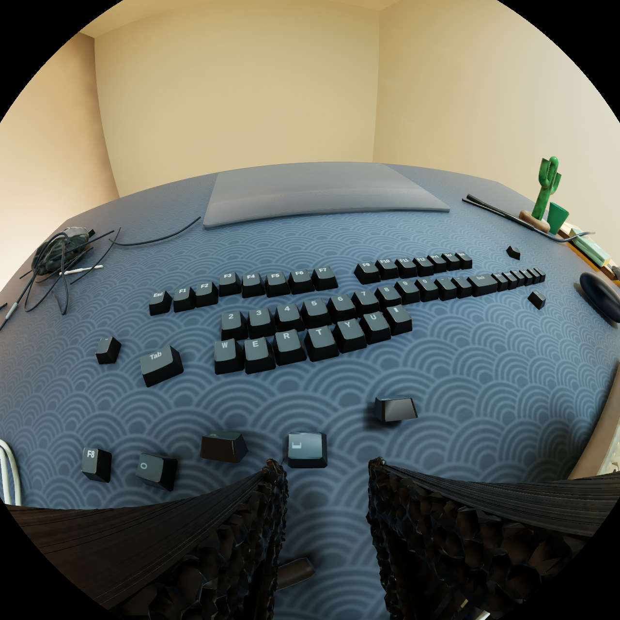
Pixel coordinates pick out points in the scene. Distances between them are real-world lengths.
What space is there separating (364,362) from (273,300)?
0.258ft

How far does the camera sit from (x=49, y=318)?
162mm

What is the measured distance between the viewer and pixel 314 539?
0.07 meters

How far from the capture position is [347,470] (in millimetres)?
97

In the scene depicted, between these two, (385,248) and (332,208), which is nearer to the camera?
(385,248)

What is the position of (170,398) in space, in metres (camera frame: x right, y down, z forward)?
(-0.079, 0.050, 0.120)

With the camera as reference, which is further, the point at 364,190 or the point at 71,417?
the point at 364,190

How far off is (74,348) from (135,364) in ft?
0.26

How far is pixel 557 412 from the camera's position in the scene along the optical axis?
0.325 feet

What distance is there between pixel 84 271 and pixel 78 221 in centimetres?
36.3

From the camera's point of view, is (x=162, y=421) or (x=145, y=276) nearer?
(x=162, y=421)

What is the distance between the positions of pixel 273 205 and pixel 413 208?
0.19 m

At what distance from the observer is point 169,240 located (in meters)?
0.26

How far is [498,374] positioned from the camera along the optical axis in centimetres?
12.7

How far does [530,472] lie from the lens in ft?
0.26

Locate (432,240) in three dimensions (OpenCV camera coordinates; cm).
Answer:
(14.0, -8.0, 25.3)

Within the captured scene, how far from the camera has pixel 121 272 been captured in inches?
8.37
